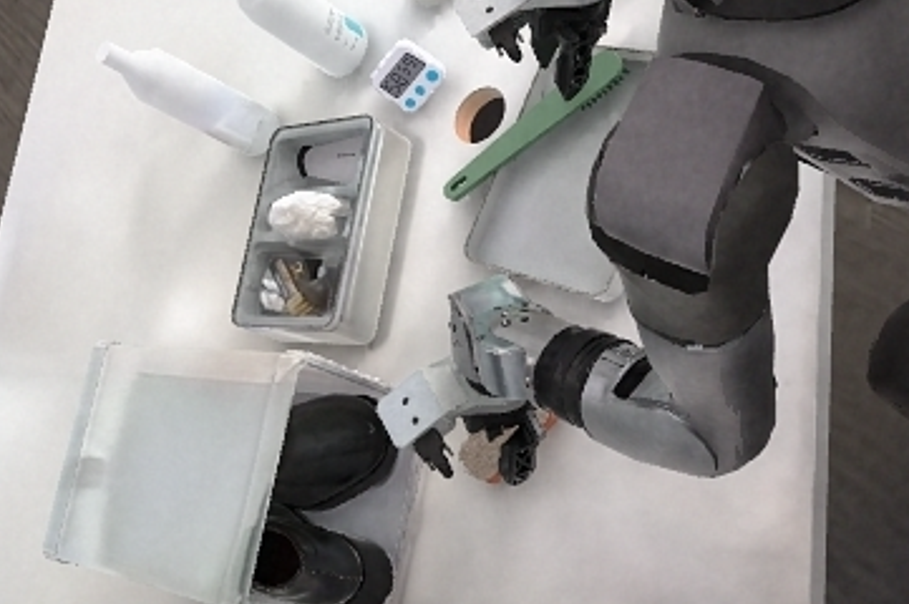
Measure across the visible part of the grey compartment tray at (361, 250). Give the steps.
True size ≈ 22.9 cm
Opposite edges: (299, 342), (344, 118)
Apparent size = √((344 − 299)² + (342 − 118)²) = 228 px
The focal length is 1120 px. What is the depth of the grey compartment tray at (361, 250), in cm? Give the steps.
Distance = focal length × true size / apparent size = 1120 × 22.9 / 228 = 112.5 cm
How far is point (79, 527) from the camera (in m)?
1.028
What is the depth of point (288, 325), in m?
1.084
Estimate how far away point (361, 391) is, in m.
1.019
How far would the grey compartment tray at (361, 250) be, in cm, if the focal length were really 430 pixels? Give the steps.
Distance = focal length × true size / apparent size = 430 × 22.9 / 228 = 43.2 cm
